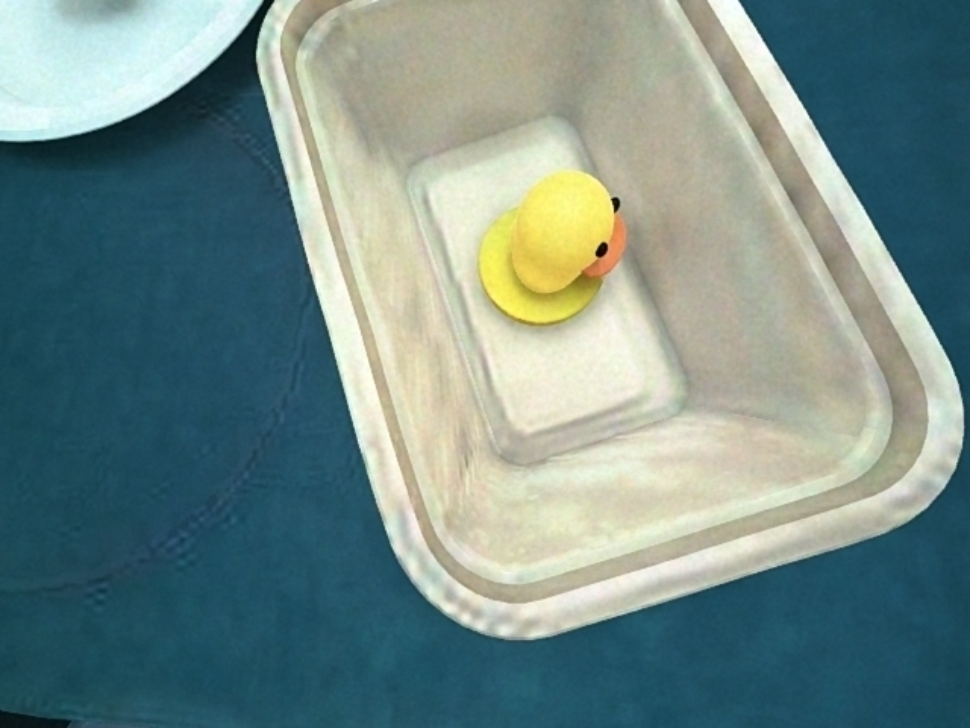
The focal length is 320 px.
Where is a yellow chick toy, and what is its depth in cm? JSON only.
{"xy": [578, 213], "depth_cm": 8.8}
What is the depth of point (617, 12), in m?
0.105
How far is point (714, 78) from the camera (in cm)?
8.7
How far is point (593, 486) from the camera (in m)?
0.094
